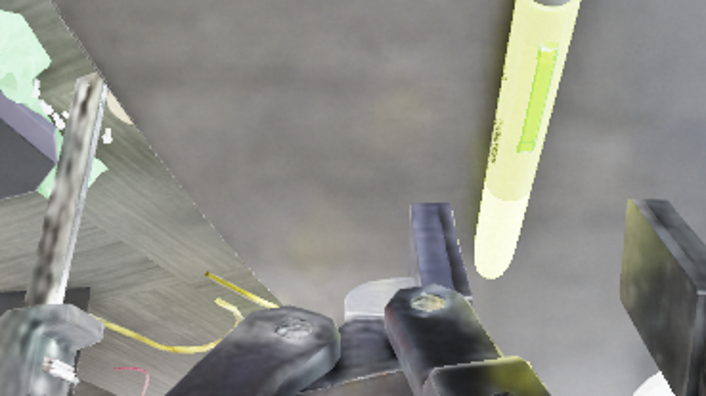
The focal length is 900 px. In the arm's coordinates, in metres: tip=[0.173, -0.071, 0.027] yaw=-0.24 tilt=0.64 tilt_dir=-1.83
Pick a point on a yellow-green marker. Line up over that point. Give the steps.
Yellow-green marker: at (548, 37)
Where the gripper would land: (512, 62)
Error right in the picture ≈ 0.005 m
Error up in the picture ≈ 0.012 m
Picture right, in the arm's axes = (cos(yaw), sin(yaw)) = (cos(-0.24), sin(-0.24)) = (0.971, -0.238)
Picture up, in the arm's axes = (-sin(yaw), cos(yaw)) = (0.238, 0.971)
Move = error right * picture right + error up * picture up = 0.005 * (0.971, -0.238) + 0.012 * (0.238, 0.971) = (0.008, 0.010) m
New position = tip + move = (0.173, -0.071) + (0.008, 0.010) = (0.181, -0.061) m
Length of the move = sqrt(0.008^2 + 0.010^2) = 0.013 m
Lined up to begin with (within 0.02 m)? 0.013 < 0.02, so yes
